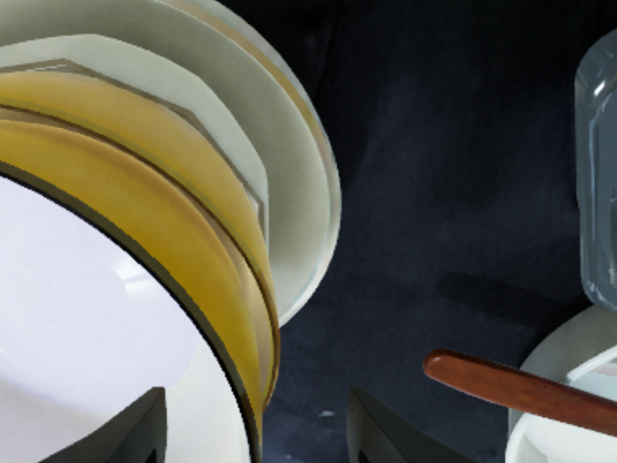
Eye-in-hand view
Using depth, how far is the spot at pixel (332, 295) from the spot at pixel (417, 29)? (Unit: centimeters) The segment joining the spot at pixel (332, 295) and the spot at pixel (417, 29) has a length of 13.8 cm.
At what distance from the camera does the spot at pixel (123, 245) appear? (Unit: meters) The distance from the camera to the spot at pixel (123, 245) is 0.094 m.
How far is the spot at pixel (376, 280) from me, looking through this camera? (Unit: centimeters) Along the camera's viewing axis, the spot at pixel (376, 280) is 29.1 cm out.
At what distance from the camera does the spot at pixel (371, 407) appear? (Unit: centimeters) Relative to the camera, the spot at pixel (371, 407) sits at a depth of 11.9 cm.
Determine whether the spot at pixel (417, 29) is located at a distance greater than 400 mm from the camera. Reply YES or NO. NO
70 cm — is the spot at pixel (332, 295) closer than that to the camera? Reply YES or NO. YES
